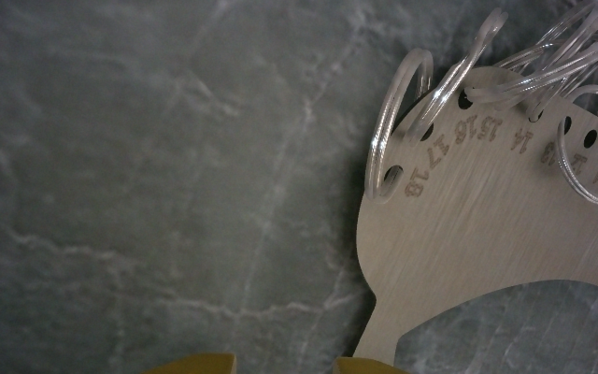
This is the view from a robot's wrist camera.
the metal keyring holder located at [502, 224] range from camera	12.9 centimeters
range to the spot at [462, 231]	12.3 centimeters
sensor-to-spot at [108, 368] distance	9.6 centimeters
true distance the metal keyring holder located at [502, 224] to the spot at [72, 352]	7.8 centimeters
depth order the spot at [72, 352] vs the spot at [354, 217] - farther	The spot at [354, 217]
